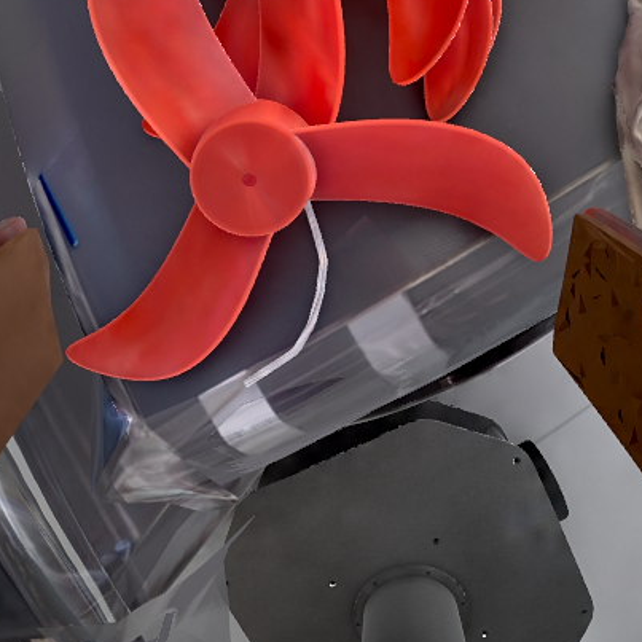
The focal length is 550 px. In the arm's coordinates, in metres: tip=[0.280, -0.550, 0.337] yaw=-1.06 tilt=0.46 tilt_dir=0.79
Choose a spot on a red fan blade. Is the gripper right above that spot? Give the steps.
Red fan blade: at (281, 169)
Going straight down, the gripper lands at: (362, 299)
Gap right in the image ≈ -0.038 m
Gap up in the image ≈ 0.069 m
Image right, in the arm's axes = (cos(yaw), sin(yaw)) = (cos(-1.06), sin(-1.06)) = (0.489, -0.872)
Image up, in the arm's axes = (-sin(yaw), cos(yaw)) = (0.872, 0.489)
Move = gap right * image right + gap up * image up = -0.038 * (0.489, -0.872) + 0.069 * (0.872, 0.489) = (0.042, 0.067) m
Target = tip + move = (0.280, -0.550) + (0.042, 0.067) = (0.322, -0.483) m
Distance to move = sqrt(0.042^2 + 0.067^2) = 0.079 m
Lined up (within 0.02 m)? 0.079 >= 0.02, so no
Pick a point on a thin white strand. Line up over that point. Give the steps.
Thin white strand: at (321, 292)
Going straight down, the gripper lands at: (362, 299)
Gap right in the image ≈ -0.027 m
Gap up in the image ≈ 0.006 m
Image right, in the arm's axes = (cos(yaw), sin(yaw)) = (cos(-1.06), sin(-1.06)) = (0.489, -0.872)
Image up, in the arm's axes = (-sin(yaw), cos(yaw)) = (0.872, 0.489)
Move = gap right * image right + gap up * image up = -0.027 * (0.489, -0.872) + 0.006 * (0.872, 0.489) = (-0.008, 0.026) m
Target = tip + move = (0.280, -0.550) + (-0.008, 0.026) = (0.272, -0.524) m
Distance to move = sqrt((-0.008)^2 + 0.026^2) = 0.027 m
Lined up to begin with (within 0.02 m)? 0.027 >= 0.02, so no
